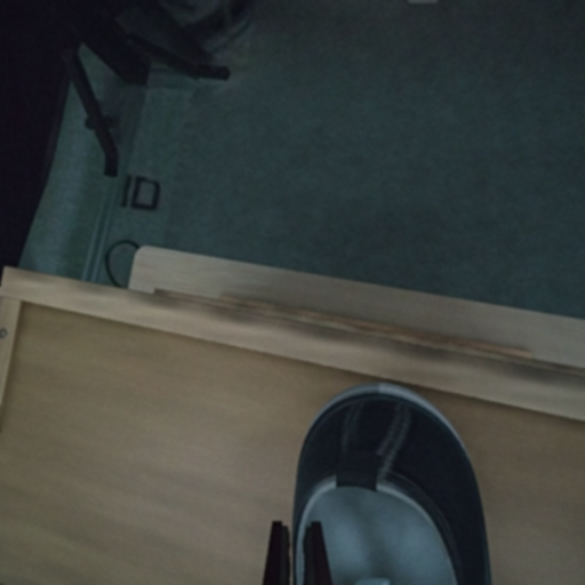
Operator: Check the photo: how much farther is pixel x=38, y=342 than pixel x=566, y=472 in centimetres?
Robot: roughly 7.2 centimetres
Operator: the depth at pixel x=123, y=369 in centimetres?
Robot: roughly 24.3 centimetres
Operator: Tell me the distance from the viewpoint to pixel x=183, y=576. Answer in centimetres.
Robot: roughly 22.5 centimetres
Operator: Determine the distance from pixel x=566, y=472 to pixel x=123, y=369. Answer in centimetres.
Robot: roughly 25.2 centimetres
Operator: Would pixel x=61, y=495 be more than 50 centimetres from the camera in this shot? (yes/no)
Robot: no
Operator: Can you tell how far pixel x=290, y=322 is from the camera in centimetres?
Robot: roughly 21.7 centimetres
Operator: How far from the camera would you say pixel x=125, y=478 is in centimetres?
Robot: roughly 23.8 centimetres
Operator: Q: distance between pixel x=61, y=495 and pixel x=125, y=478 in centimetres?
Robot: roughly 4.9 centimetres
